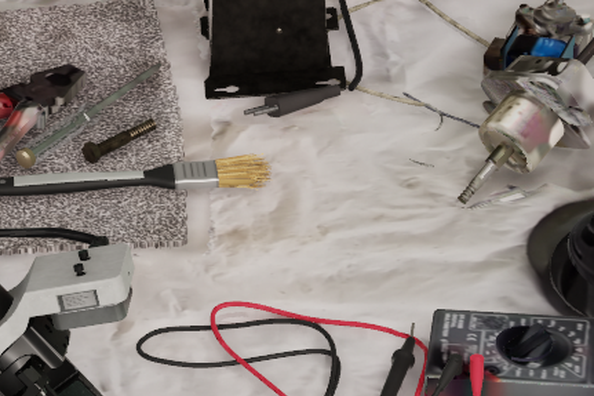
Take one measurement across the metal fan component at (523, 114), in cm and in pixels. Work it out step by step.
Physical size: about 6.6 cm
Opposite edges: (504, 70), (543, 158)
Apparent size = sqrt((543 - 504)^2 + (158 - 70)^2) = 96 px
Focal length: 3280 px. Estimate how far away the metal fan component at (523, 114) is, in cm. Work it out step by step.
Depth = focal length * physical size / apparent size = 3280 * 6.6 / 96 = 225.5 cm
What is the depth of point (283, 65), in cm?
231.1
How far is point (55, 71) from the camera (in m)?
2.308
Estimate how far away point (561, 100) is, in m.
2.152
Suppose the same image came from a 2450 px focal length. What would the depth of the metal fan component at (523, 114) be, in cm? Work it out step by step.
Depth = focal length * physical size / apparent size = 2450 * 6.6 / 96 = 168.4 cm
